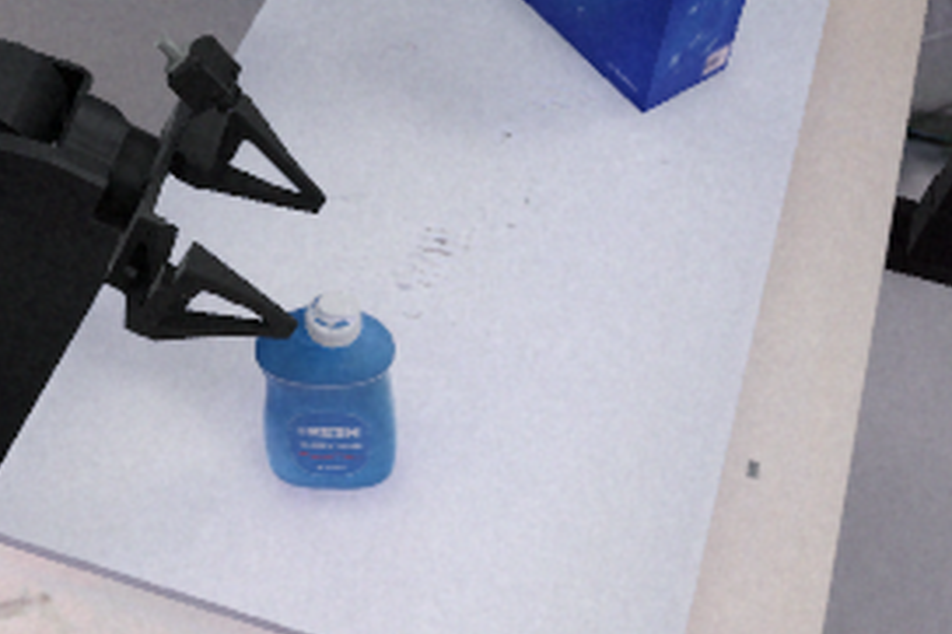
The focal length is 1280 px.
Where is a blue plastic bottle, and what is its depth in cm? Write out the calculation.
Position in the image: (306, 383)
Endpoints: (263, 400), (395, 394)
Apparent size = sqrt((395 - 263)^2 + (400 - 394)^2) = 132 px
Real size: about 8.6 cm
Distance from the camera = focal length * real size / apparent size = 1280 * 8.6 / 132 = 83.4 cm
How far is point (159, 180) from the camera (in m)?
0.668
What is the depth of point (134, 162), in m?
0.674
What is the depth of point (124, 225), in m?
0.690
